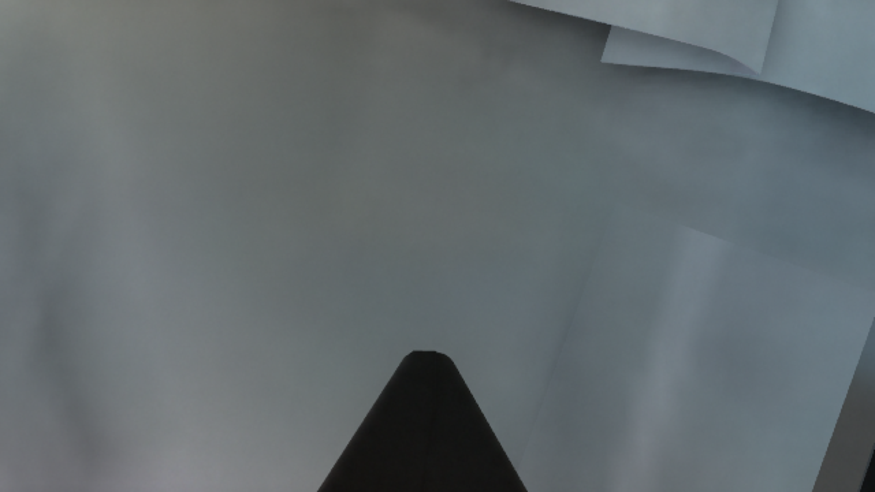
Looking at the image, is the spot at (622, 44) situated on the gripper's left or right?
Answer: Looks like right.
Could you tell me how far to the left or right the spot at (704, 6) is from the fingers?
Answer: Approximately 4.3cm to the right.
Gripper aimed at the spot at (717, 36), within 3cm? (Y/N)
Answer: N
